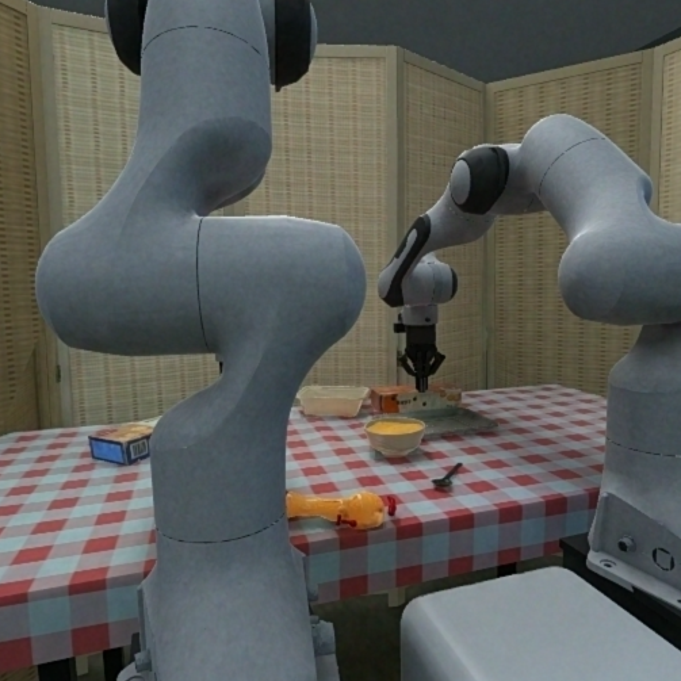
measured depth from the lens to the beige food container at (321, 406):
1.28 m
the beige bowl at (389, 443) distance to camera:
0.95 m
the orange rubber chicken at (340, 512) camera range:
0.69 m
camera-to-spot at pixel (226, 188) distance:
0.44 m
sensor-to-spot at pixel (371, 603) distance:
1.68 m
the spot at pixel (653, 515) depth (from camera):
0.54 m
